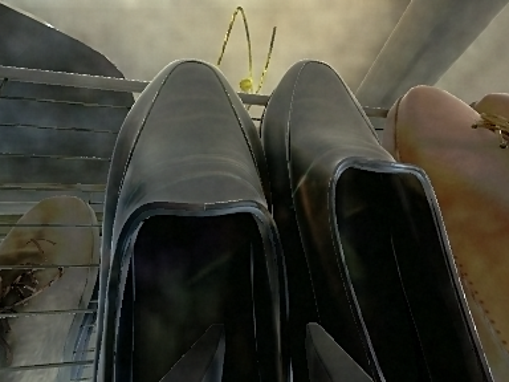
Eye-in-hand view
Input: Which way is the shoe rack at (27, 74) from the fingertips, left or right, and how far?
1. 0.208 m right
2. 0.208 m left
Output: 2
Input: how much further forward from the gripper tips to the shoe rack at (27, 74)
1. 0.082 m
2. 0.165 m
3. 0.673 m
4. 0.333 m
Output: 2
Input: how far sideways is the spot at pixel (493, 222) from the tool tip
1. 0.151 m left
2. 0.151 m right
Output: 2
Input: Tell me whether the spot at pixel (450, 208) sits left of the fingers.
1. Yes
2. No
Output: 2
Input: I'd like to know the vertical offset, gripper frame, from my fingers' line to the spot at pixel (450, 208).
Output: 0.017 m up
